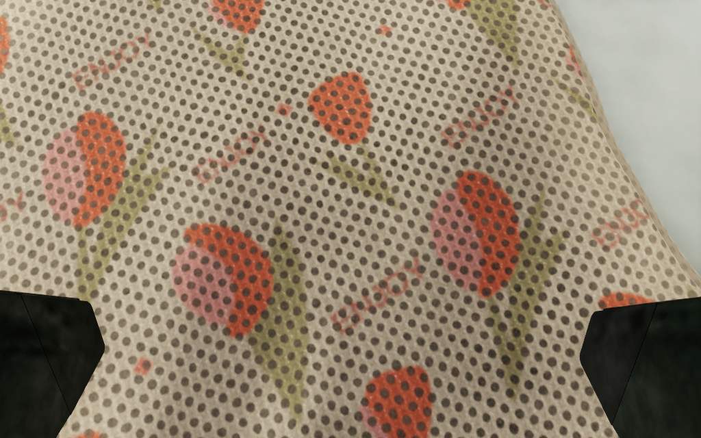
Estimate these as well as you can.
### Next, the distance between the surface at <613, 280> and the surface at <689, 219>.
about 6.0 cm

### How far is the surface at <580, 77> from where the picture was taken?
about 15.0 cm

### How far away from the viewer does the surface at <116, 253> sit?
about 13.3 cm

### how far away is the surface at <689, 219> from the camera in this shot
about 16.9 cm

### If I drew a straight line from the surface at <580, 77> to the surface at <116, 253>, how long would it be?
about 13.7 cm

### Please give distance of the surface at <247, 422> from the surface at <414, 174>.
about 7.5 cm

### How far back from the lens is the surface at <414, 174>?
about 14.0 cm

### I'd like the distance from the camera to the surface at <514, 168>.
about 14.0 cm

